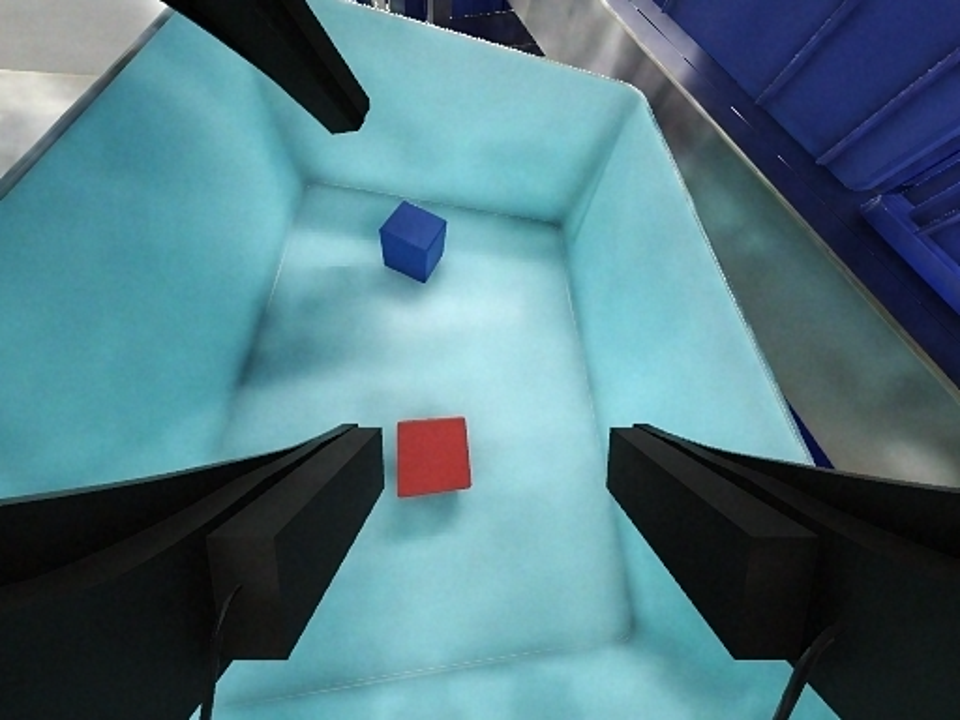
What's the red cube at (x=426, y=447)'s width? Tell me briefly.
Approximately 0.033 m.
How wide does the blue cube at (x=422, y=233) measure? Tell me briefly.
Somewhere near 0.047 m.
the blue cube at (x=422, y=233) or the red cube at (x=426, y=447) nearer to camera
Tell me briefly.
Should be the red cube.
